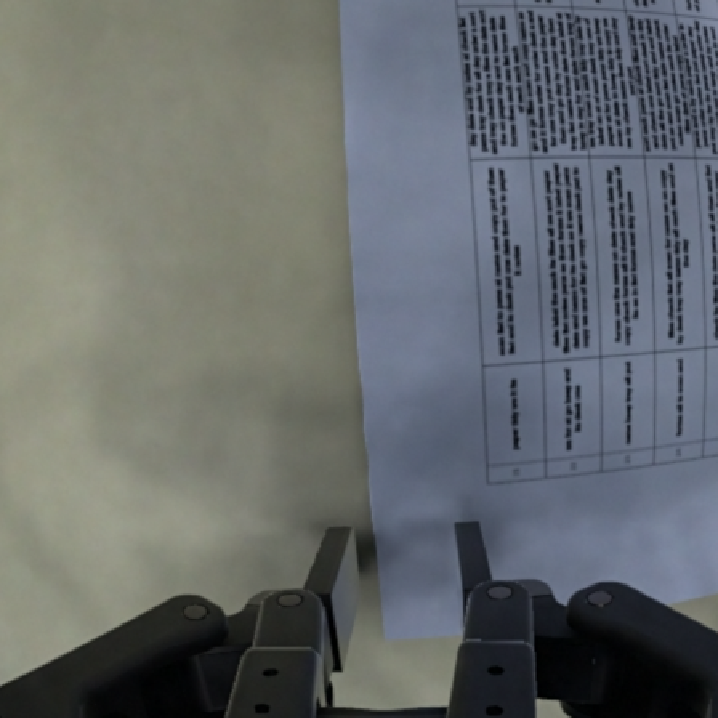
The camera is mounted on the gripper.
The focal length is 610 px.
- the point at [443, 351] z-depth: 154 millimeters
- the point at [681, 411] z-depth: 152 millimeters
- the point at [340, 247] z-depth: 153 millimeters
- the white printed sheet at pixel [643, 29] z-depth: 138 millimeters
